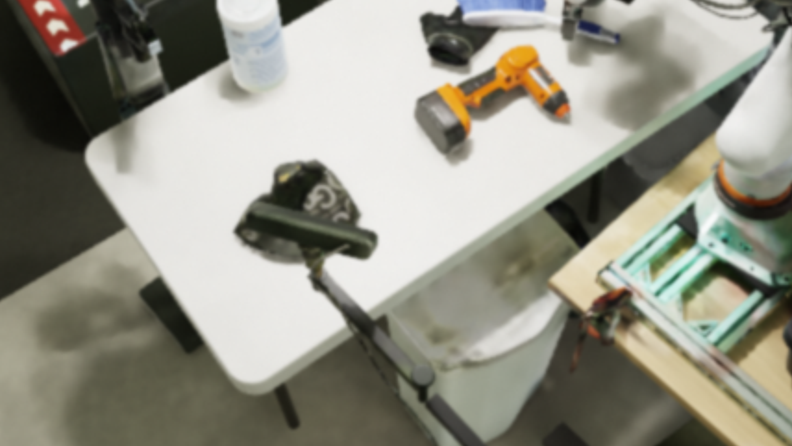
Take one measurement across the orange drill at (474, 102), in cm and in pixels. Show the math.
Physical size ≈ 26.4 cm
Endpoints: (415, 120), (554, 78)
Size in pixels = √((554 − 415)² + (120 − 78)²) = 145 px
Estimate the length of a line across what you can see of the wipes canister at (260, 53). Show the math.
Physical size ≈ 10.7 cm
Endpoints: (229, 60), (285, 48)
Size in pixels = √((285 − 229)² + (60 − 48)²) = 57 px
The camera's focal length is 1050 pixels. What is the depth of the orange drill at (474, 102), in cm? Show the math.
Distance from the camera = focal length × physical size / size in pixels = 1050 × 26.4 / 145 = 191.2 cm
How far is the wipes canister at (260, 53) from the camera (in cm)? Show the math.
Distance from the camera = focal length × physical size / size in pixels = 1050 × 10.7 / 57 = 197.1 cm
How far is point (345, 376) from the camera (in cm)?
263.5
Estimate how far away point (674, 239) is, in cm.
191.2
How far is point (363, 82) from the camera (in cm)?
201.2
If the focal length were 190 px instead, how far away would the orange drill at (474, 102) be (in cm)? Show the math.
Distance from the camera = focal length × physical size / size in pixels = 190 × 26.4 / 145 = 34.6 cm
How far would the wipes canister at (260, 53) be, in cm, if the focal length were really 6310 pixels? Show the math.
Distance from the camera = focal length × physical size / size in pixels = 6310 × 10.7 / 57 = 1184.5 cm
